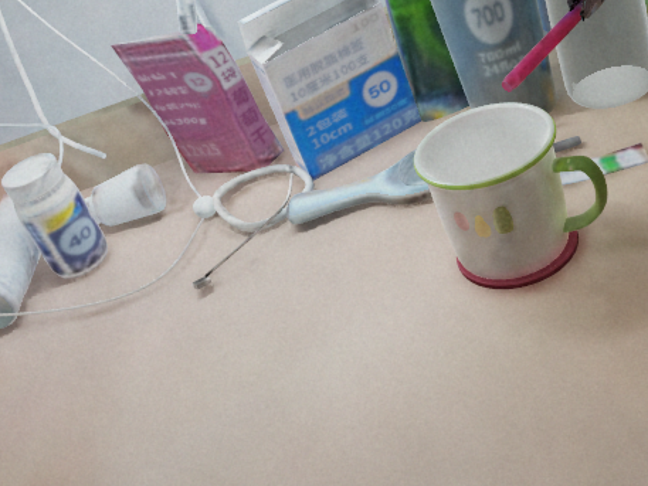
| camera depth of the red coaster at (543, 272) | 68.1 centimetres |
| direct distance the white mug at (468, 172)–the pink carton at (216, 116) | 28.8 centimetres |
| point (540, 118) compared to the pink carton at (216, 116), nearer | point (540, 118) |
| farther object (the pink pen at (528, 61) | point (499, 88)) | point (499, 88) |
